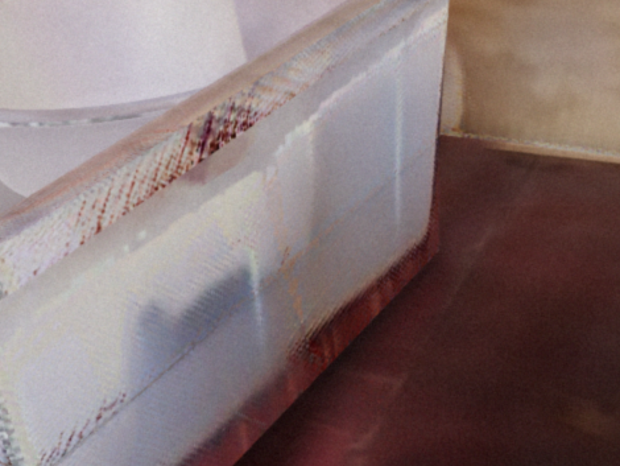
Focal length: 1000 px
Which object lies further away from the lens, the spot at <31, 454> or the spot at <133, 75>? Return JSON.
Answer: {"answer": "spot at <133, 75>"}
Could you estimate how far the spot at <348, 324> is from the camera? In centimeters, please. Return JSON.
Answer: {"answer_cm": 79.2}
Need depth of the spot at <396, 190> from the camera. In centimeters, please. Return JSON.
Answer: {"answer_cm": 81.6}
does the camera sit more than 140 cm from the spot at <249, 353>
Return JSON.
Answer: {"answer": false}
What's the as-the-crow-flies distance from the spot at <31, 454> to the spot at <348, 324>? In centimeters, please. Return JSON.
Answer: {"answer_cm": 33.5}
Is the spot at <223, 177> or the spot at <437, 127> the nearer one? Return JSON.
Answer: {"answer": "spot at <223, 177>"}
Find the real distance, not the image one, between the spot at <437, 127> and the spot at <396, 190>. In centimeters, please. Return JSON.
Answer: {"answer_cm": 7.9}
